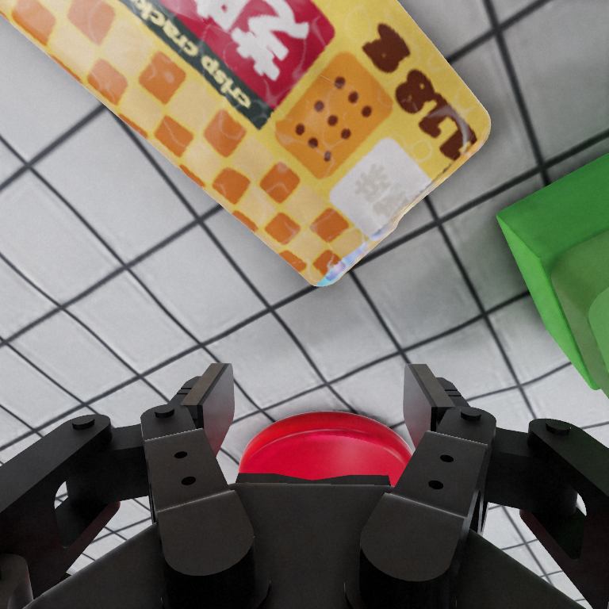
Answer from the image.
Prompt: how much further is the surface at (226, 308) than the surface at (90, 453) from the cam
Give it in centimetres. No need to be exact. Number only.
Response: 8

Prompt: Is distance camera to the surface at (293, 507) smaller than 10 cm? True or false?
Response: True

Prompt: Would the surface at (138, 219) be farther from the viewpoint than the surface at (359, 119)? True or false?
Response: True

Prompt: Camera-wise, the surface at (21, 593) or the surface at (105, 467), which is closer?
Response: surface at (21, 593)

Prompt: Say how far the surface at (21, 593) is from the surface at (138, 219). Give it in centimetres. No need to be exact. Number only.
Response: 12

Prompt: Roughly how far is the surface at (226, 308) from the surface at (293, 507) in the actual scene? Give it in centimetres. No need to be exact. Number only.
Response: 12

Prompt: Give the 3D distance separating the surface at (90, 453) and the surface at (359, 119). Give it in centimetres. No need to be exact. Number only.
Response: 11

